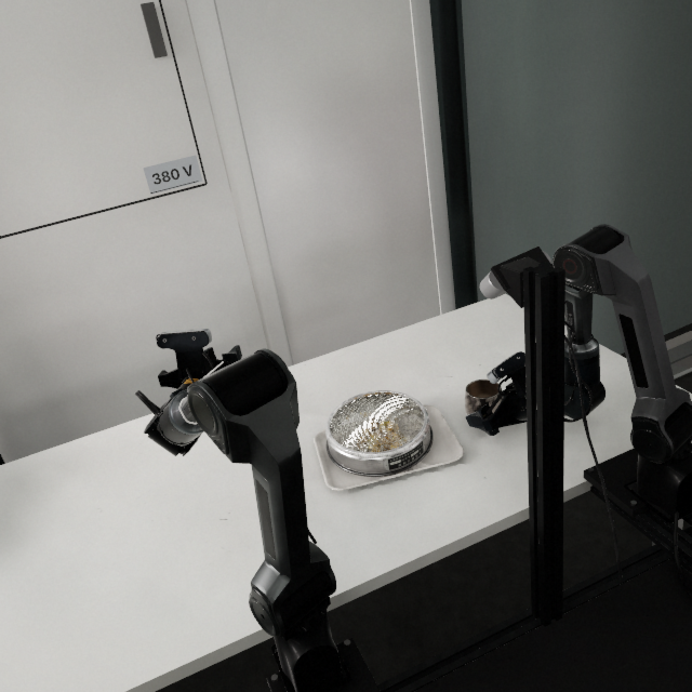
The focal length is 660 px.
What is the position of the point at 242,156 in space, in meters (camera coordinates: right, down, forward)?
(-0.282, -0.518, 1.798)

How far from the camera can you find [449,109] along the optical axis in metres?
2.02

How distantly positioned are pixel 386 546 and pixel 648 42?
2.06m

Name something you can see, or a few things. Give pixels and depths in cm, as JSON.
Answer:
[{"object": "white tray", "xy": [335, 479], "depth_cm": 120.0}, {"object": "silver sieve", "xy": [374, 467], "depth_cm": 118.0}]

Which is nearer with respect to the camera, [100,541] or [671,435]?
[671,435]

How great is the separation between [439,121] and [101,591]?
1.60m

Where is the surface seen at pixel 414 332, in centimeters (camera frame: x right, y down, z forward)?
(17.3, -3.4, 165.6)

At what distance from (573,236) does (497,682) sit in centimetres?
191.4

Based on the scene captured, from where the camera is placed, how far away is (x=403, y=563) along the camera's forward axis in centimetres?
100.6

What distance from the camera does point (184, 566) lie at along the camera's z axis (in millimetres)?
1072

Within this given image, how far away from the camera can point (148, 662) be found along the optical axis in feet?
3.02

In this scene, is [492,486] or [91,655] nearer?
[91,655]

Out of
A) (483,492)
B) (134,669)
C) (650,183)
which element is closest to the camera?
(134,669)

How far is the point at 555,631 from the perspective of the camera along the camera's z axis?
35.05 inches

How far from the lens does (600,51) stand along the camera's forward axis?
2.18m

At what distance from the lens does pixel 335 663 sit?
0.81 metres

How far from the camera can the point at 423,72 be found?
1937 millimetres

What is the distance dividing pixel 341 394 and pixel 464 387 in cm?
26.9
